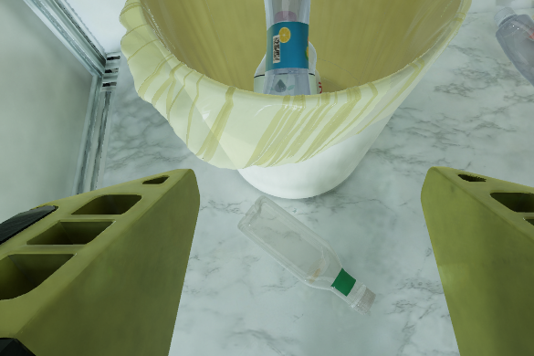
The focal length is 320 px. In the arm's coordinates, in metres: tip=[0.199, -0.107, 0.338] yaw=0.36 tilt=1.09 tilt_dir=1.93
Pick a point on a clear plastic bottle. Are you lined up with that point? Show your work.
Clear plastic bottle: pixel (320, 264)
Spot straight below the gripper: (296, 263)
Error right in the image ≈ 0.030 m
Error up in the image ≈ -0.001 m
Image right, in the arm's axes = (cos(yaw), sin(yaw)) = (cos(0.36), sin(0.36)) = (0.936, 0.352)
Image up, in the arm's axes = (-sin(yaw), cos(yaw)) = (-0.352, 0.936)
Move = error right × image right + error up × image up = 0.030 × (0.936, 0.352) + (-0.001) × (-0.352, 0.936) = (0.028, 0.010) m
Target = tip + move = (0.199, -0.107) + (0.028, 0.010) = (0.227, -0.097) m
Length of the move = √(0.028² + 0.010²) = 0.030 m
Lined up (within 0.02 m)? 0.030 ≥ 0.02, so no
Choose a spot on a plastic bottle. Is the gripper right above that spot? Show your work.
Plastic bottle: pixel (286, 11)
Spot straight below the gripper: (296, 263)
Error right in the image ≈ -0.011 m
Error up in the image ≈ 0.226 m
Image right, in the arm's axes = (cos(yaw), sin(yaw)) = (cos(0.36), sin(0.36)) = (0.936, 0.352)
Image up, in the arm's axes = (-sin(yaw), cos(yaw)) = (-0.352, 0.936)
Move = error right × image right + error up × image up = -0.011 × (0.936, 0.352) + 0.226 × (-0.352, 0.936) = (-0.090, 0.208) m
Target = tip + move = (0.199, -0.107) + (-0.090, 0.208) = (0.109, 0.101) m
Length of the move = √((-0.090)² + 0.208²) = 0.227 m
Lined up (within 0.02 m)? 0.227 ≥ 0.02, so no
